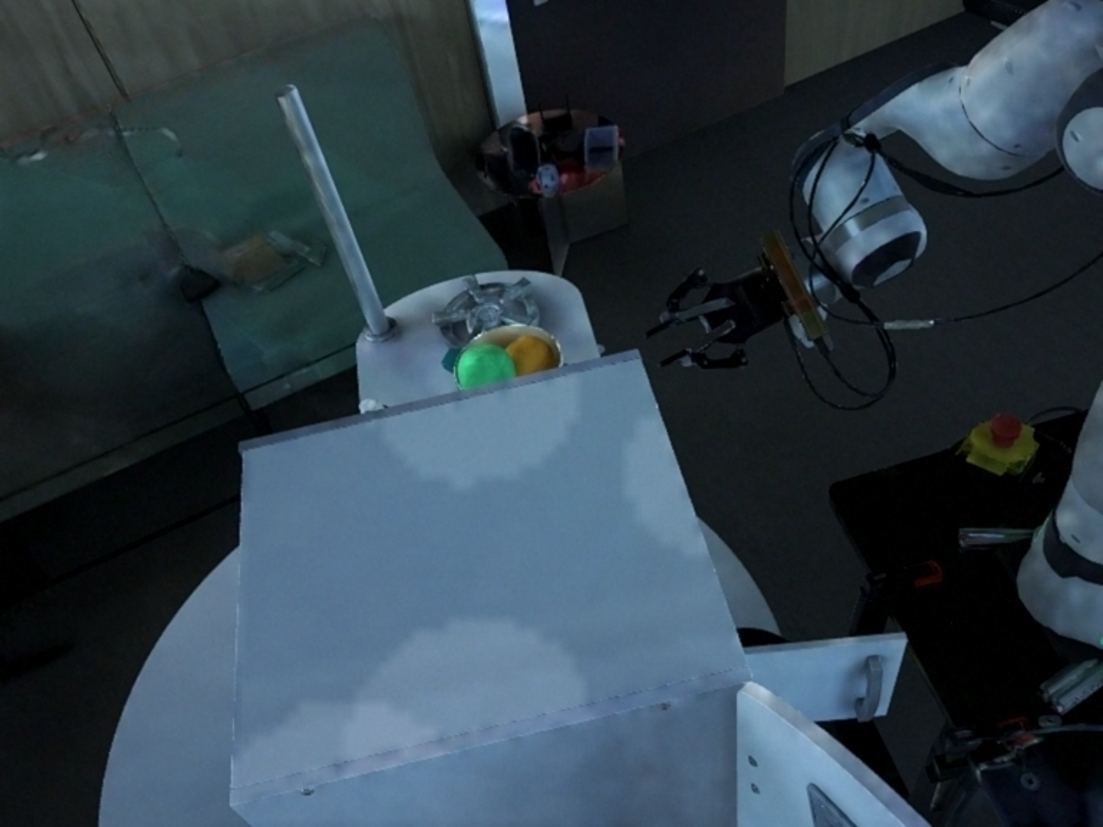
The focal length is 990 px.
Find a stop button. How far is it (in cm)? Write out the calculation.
Location: (994, 444)
Endpoints: (970, 435), (1033, 462)
Size in pixels = √((1033 − 970)² + (462 − 435)²) = 69 px
Physical size ≈ 9.0 cm
Depth = focal length × physical size ÷ size in pixels = 990 × 9.0 ÷ 69 = 129.1 cm
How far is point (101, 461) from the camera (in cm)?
244.9
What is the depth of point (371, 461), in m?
0.655
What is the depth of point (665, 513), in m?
0.594
